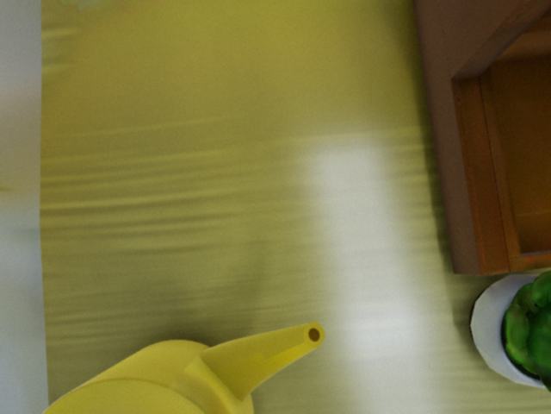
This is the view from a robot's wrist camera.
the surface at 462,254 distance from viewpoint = 31.8 cm
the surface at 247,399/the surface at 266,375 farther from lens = the surface at 247,399
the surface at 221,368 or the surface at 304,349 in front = the surface at 304,349
